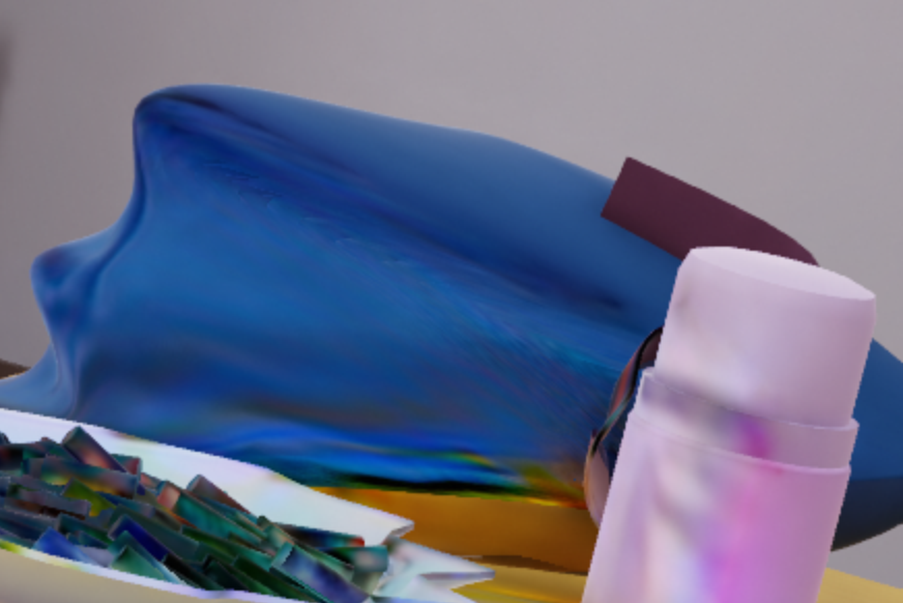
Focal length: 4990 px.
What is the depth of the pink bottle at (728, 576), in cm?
142.3
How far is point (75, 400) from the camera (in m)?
1.52
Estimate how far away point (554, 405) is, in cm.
151.5
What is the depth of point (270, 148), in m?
1.53
